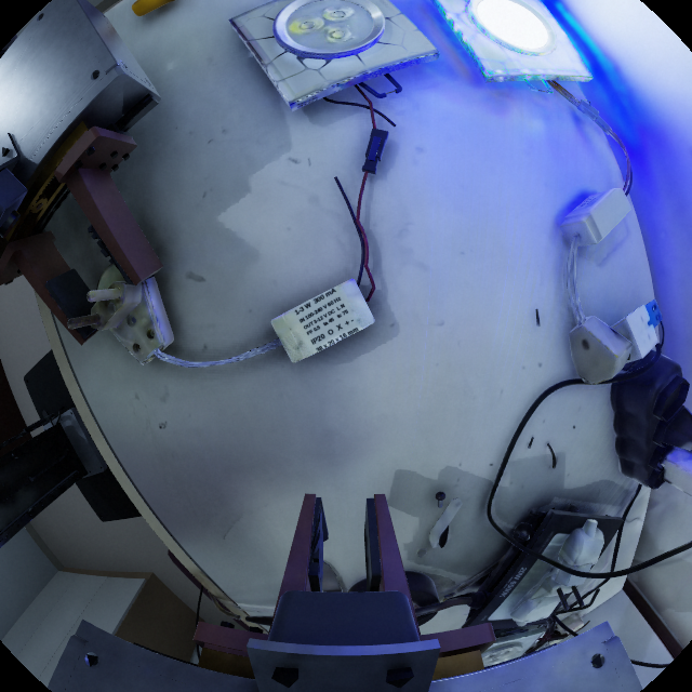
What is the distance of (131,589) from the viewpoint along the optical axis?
0.988 metres

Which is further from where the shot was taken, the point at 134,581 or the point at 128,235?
the point at 134,581

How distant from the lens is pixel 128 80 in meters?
0.069

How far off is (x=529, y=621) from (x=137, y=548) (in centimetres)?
175.0

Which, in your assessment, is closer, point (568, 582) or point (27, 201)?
point (27, 201)

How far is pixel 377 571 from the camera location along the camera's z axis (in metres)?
0.079

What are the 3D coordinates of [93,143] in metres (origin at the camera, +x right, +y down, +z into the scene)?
(-0.099, -0.080, 0.076)

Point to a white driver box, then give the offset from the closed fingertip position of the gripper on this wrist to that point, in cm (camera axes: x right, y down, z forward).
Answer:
(298,325), offset (-1.9, -7.8, 1.0)

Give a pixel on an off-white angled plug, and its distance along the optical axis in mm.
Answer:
(596, 359), 123 mm

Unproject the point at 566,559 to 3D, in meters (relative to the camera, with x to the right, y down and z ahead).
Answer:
(0.144, 0.140, 0.135)

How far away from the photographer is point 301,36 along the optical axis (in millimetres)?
98

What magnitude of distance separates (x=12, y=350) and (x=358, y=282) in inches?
72.31

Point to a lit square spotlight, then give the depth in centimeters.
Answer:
(490, 40), 9.9 centimeters

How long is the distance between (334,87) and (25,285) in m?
1.626

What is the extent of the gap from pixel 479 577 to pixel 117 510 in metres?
0.863

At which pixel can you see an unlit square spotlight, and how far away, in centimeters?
(288, 36), 9.8 centimeters

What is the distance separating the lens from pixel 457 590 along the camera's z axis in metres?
0.178

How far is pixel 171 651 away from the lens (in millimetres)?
875

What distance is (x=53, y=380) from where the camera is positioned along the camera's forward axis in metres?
0.525

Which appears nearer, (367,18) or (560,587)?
(367,18)

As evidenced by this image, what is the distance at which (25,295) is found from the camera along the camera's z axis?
86.5cm
